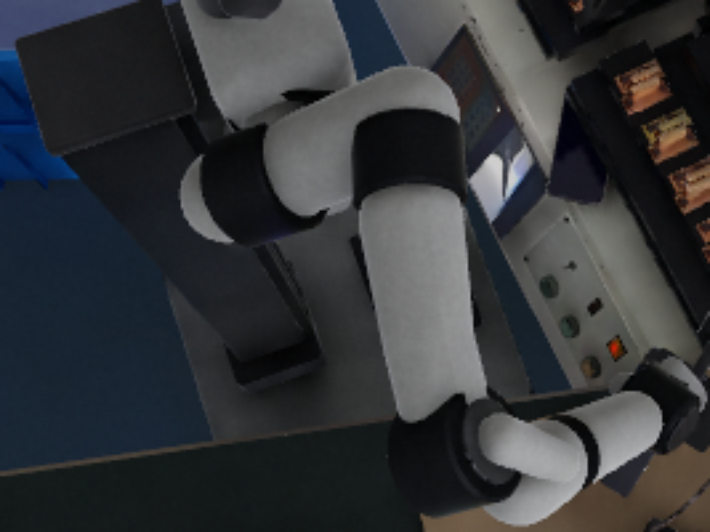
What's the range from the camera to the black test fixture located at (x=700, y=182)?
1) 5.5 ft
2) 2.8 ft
1
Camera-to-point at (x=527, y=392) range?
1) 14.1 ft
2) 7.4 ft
2
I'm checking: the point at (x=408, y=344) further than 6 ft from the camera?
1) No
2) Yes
1
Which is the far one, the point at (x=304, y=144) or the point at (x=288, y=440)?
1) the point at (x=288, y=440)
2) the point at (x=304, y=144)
1
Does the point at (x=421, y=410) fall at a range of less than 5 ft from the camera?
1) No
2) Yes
2
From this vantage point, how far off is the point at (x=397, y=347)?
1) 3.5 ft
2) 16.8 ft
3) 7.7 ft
1
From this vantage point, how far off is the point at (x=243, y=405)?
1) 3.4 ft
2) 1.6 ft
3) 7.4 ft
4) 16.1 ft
3
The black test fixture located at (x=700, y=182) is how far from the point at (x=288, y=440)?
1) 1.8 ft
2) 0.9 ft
1
